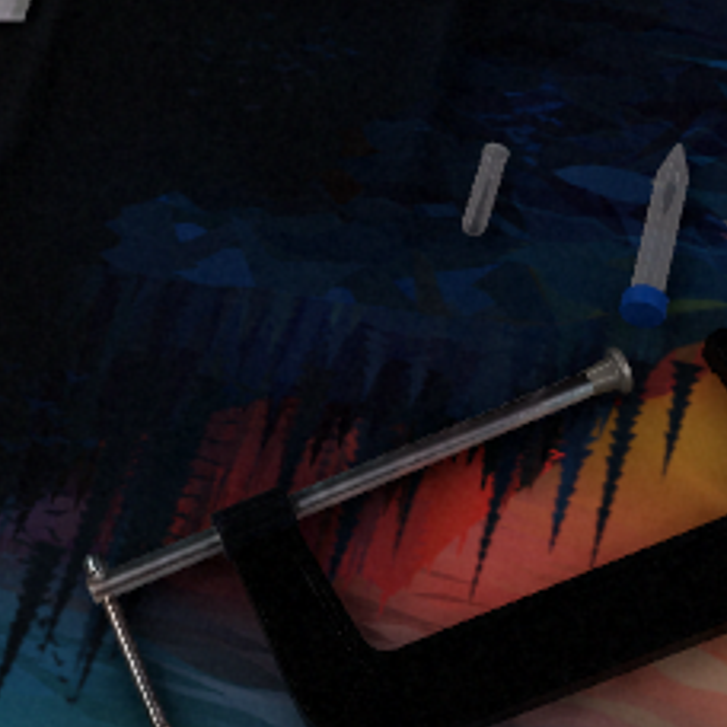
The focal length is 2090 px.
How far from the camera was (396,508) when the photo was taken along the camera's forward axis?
998 mm

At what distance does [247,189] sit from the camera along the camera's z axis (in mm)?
1097

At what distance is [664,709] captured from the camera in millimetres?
946

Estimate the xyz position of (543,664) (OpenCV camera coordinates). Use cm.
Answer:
(8.0, 13.4, 94.2)

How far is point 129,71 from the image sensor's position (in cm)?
113.9

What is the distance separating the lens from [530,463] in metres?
1.011

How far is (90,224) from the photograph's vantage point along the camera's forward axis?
1085 millimetres

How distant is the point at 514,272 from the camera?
106.9 cm

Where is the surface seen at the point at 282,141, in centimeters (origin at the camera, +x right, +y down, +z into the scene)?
(-4.3, -11.9, 111.3)

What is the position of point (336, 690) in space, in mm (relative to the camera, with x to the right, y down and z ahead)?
(-12, 146, 935)

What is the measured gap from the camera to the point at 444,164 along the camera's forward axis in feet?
3.620

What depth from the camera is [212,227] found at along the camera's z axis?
1084 mm
